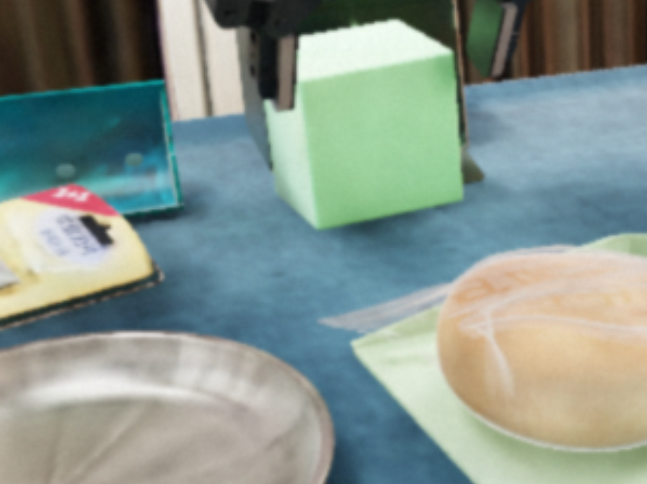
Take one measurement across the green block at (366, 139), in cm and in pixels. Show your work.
Physical size ≈ 9.0 cm
Endpoints: (352, 28), (377, 218)
Size in pixels = sqrt((377 - 352)^2 + (218 - 28)^2) = 192 px
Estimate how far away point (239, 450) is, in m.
0.265
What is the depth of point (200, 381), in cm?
29.4
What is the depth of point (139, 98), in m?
0.460
